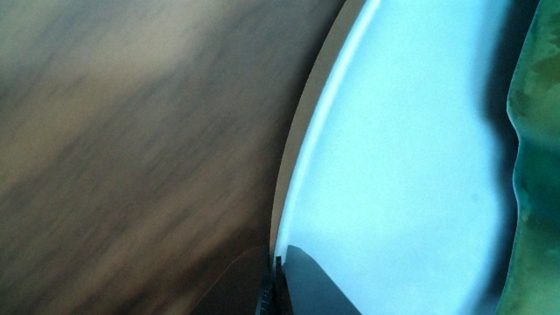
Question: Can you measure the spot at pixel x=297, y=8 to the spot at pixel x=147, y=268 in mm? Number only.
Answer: 63

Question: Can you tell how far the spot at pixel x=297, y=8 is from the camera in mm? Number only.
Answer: 90

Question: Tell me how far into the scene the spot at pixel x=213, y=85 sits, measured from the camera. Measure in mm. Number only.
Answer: 90

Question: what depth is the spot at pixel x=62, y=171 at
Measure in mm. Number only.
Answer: 84

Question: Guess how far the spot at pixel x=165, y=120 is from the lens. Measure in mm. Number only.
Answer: 88

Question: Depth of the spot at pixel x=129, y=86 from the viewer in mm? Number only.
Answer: 83

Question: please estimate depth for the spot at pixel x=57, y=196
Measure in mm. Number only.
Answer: 86

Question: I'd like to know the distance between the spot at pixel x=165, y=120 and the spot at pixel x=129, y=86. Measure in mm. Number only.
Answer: 9

